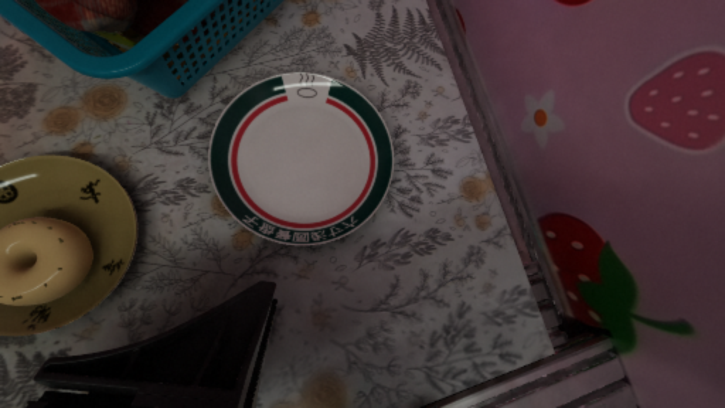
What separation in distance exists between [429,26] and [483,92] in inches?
4.60

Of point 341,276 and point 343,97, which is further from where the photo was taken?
point 343,97

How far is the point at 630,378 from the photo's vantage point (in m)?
0.313

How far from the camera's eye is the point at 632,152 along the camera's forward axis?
256 mm

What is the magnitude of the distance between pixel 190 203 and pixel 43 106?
0.171 meters

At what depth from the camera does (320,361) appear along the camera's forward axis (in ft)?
0.930

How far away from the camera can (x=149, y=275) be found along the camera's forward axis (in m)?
0.279

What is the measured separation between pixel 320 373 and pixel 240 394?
0.447ft

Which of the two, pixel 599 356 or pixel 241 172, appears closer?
pixel 241 172

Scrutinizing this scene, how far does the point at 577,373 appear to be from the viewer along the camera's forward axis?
310mm

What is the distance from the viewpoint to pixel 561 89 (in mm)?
306

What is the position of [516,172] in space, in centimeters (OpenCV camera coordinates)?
(20.2, -4.2, 40.0)

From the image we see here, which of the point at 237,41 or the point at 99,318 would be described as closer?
the point at 99,318

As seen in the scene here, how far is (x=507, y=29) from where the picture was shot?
354 millimetres

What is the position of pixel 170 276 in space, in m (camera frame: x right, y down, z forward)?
(-0.177, 0.067, 0.281)

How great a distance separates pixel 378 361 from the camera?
291mm

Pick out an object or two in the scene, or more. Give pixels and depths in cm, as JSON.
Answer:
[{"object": "white plate", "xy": [268, 170], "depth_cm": 30.9}, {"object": "blue basket", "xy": [101, 63], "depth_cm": 20.5}, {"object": "beige donut", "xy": [44, 254], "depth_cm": 23.7}]

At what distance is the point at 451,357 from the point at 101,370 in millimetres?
274
